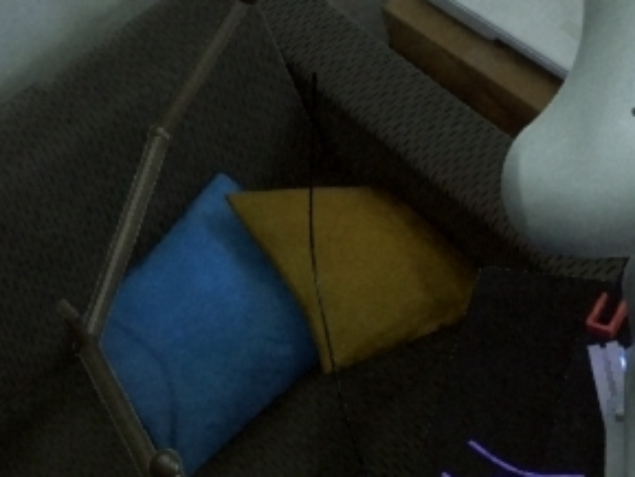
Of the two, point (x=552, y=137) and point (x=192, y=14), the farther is point (x=192, y=14).
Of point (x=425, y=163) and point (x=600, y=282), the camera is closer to point (x=600, y=282).
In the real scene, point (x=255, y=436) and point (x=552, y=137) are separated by 89 centimeters, point to point.
